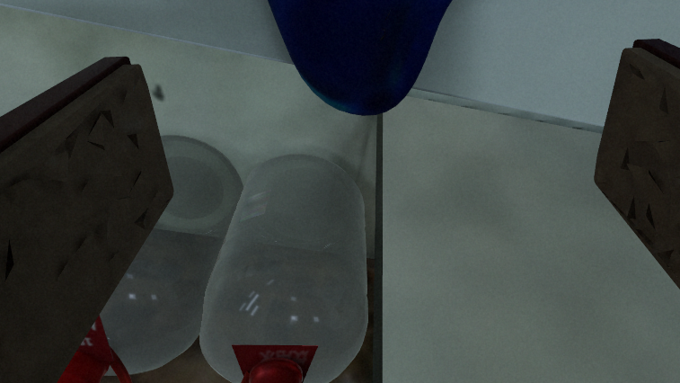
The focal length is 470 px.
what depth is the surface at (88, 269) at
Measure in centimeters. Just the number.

5.5

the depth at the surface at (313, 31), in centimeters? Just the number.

13.4

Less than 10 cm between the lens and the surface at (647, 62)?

yes

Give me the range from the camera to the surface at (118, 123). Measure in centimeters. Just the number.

6.1

